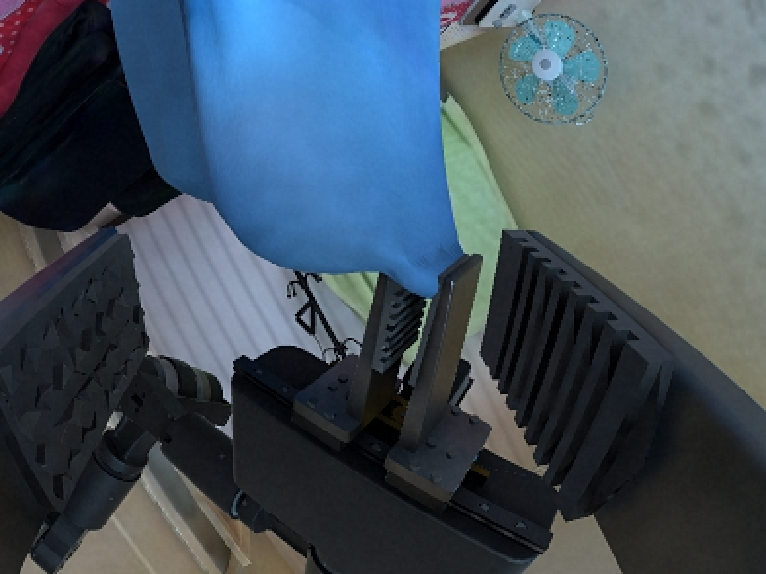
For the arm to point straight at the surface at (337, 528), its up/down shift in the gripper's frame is 13.3cm down.
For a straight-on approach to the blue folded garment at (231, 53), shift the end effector 2.0cm left and 4.2cm up.
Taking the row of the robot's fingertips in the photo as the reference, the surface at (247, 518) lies below it.
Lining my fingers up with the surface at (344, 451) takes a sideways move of 1.0cm right.
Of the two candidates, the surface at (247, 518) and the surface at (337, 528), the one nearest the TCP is the surface at (337, 528).
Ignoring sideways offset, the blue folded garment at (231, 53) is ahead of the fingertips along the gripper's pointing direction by 3.7cm.
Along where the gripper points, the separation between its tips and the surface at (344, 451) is 4.8cm.
